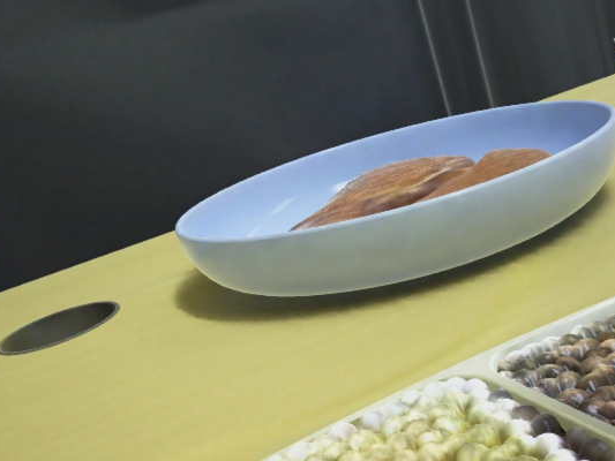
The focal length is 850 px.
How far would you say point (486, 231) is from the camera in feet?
1.022

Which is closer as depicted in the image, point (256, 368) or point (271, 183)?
point (256, 368)

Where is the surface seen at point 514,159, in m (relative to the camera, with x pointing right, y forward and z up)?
(0.094, 0.385, 0.032)

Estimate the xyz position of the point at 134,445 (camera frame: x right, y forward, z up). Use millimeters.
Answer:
(-53, 257, -65)

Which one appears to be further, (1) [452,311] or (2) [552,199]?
(2) [552,199]

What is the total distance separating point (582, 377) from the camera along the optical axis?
0.616 ft

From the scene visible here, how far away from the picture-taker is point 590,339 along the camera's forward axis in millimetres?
202

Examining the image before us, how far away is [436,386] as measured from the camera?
0.196 metres

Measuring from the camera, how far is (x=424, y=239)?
0.307m

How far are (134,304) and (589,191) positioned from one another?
221mm

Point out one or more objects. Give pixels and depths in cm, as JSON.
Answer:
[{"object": "blue plate", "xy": [504, 214], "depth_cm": 31.1}, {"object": "white divided dish", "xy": [477, 369], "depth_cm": 19.8}]

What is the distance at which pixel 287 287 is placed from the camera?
0.334 m

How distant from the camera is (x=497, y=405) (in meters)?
0.180

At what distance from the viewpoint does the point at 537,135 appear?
454 mm

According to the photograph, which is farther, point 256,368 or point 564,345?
point 256,368

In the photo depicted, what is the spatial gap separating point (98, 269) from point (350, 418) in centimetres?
37.0

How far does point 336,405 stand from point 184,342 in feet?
0.366
